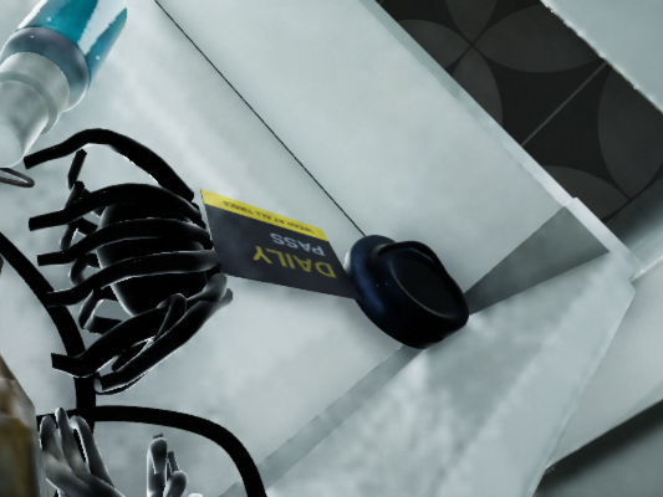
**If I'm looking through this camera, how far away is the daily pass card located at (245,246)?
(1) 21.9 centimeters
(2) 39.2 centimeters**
1

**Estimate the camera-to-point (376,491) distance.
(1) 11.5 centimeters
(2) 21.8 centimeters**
1

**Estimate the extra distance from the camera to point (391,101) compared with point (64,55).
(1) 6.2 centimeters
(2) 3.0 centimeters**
1

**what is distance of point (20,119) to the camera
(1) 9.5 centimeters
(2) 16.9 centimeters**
2

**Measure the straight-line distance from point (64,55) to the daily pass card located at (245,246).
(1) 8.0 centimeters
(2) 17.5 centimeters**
1

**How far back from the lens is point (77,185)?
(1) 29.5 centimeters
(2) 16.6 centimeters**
2

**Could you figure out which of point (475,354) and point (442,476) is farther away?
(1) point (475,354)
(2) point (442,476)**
1

